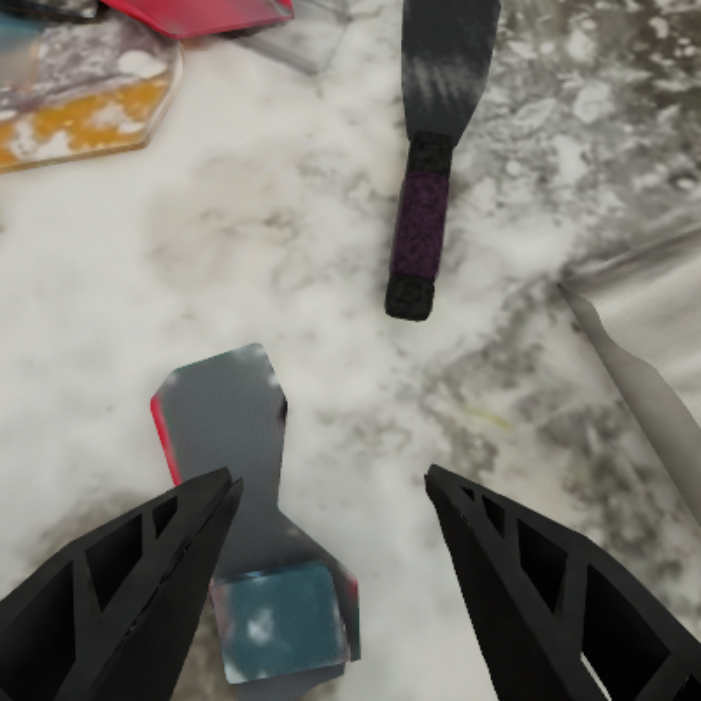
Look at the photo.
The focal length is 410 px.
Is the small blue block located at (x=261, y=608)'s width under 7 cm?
Yes.
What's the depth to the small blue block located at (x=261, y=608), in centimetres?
Somewhere near 13.6 cm.
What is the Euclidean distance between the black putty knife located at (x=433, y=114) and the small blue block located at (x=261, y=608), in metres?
That's roughly 0.203 m.
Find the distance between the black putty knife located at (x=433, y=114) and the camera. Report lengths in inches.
About 7.0 in from the camera.
